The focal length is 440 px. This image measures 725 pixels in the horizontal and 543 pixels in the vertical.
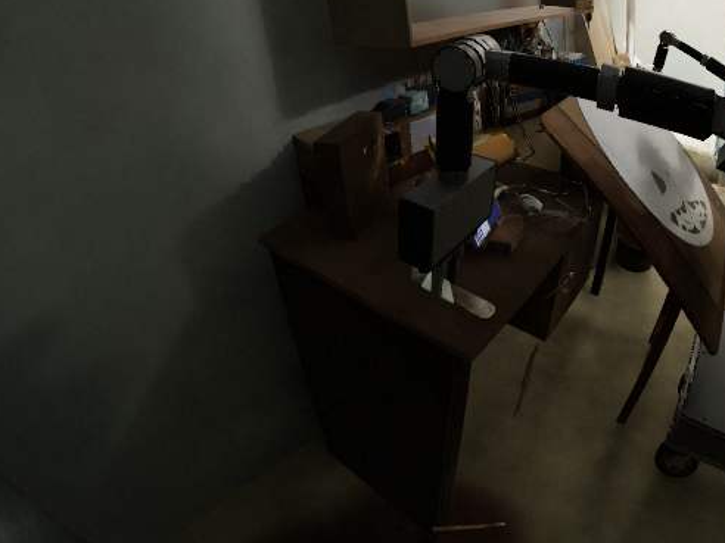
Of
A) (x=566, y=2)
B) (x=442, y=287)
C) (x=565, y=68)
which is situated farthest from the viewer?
(x=566, y=2)

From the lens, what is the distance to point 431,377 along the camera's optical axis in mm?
657

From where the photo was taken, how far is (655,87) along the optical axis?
31.8cm

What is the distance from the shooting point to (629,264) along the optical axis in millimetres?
1845

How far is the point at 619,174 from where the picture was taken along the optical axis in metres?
0.868

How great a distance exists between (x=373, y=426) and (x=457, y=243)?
55.2cm

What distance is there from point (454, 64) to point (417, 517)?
3.542 feet

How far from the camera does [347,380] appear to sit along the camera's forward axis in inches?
35.35

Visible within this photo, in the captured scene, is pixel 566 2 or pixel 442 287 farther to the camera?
pixel 566 2

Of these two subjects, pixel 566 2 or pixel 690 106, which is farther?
pixel 566 2

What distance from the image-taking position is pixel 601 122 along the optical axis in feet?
3.127

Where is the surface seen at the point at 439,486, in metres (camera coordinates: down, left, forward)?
(0.451, -0.168, 0.844)

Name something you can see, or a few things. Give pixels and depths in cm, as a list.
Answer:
- brown wooden block [507,227]: 74.1 cm
- white oval patterned board [640,142]: 101.3 cm
- brown rectangular sheet [697,261]: 87.5 cm
- flat blade [470,305]: 57.8 cm
- drawing board [596,161]: 85.5 cm

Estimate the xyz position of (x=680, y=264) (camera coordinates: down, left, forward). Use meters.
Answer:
(-0.003, -0.730, 0.832)

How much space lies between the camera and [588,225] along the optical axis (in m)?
0.830

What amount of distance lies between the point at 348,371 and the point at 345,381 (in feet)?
0.166

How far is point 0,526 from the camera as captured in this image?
1.660 ft

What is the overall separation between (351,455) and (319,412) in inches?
6.10
